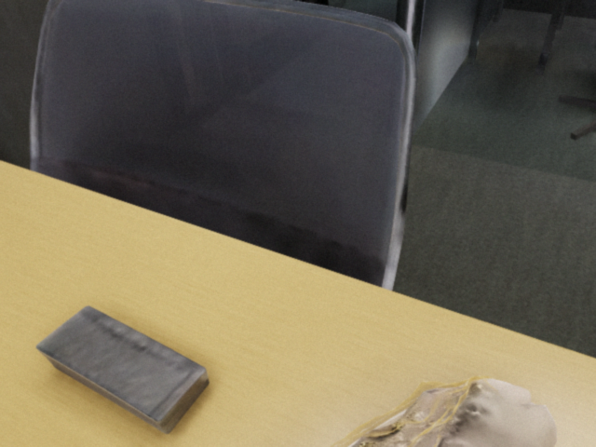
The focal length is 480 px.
1. What does the dark grey block measure lengthwise?
A: 0.119 m
B: 0.220 m
A: 0.119 m
